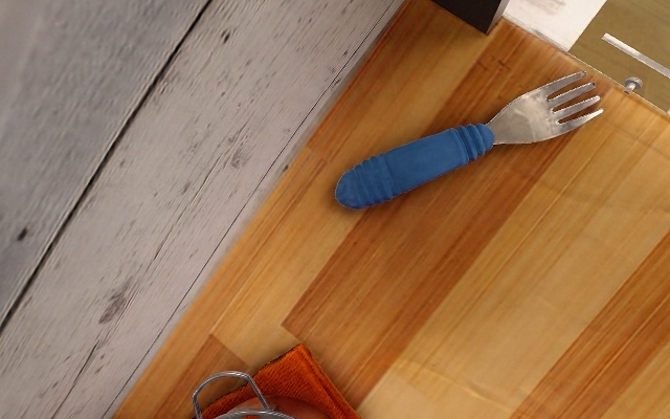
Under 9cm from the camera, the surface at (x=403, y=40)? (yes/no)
no

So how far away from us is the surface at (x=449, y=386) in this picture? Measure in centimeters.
Roughly 19.5cm.

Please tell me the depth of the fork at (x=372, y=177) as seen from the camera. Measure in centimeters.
Roughly 18.9cm.

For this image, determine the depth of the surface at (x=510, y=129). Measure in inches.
Close to 7.3in.

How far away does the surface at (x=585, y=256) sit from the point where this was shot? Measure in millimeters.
Approximately 184mm.

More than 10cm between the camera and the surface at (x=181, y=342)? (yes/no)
yes

